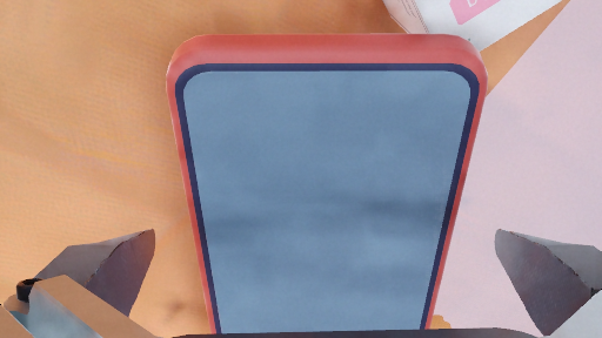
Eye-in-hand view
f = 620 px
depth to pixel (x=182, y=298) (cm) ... 23.0
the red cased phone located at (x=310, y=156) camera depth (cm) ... 16.2
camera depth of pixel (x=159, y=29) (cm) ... 17.4
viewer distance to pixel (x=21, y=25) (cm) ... 16.5
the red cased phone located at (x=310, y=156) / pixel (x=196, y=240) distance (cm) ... 4.8
